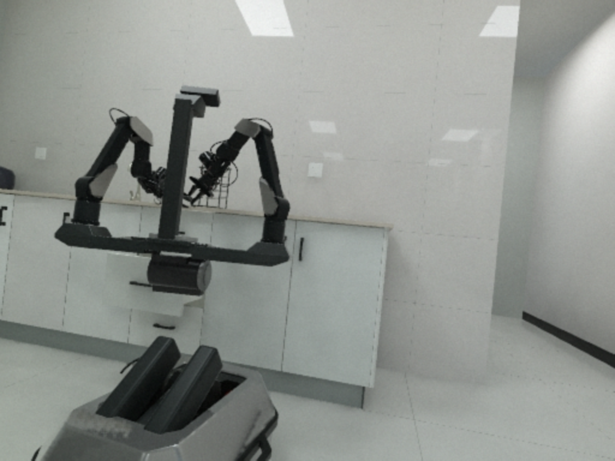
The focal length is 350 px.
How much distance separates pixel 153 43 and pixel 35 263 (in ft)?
5.205

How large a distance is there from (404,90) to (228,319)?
159.0 cm

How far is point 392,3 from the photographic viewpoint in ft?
6.754

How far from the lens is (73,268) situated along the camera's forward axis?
176.1 centimetres

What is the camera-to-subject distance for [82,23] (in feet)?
8.173

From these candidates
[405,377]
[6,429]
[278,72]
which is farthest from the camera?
[278,72]

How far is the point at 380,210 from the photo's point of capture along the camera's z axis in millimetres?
2033

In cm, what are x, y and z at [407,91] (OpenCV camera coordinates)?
(58.1, -80.4, 202.4)

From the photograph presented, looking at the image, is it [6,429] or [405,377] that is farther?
[405,377]

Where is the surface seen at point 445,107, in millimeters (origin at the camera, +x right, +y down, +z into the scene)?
(780, -698, 1980)

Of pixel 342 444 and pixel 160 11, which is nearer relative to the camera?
pixel 342 444

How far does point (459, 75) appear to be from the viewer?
6.464 feet

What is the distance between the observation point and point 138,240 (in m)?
1.175

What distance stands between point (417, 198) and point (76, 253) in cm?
183.3

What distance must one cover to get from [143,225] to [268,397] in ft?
3.468

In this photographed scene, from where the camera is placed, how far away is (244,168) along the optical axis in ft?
7.249

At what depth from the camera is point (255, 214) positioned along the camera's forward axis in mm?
1560
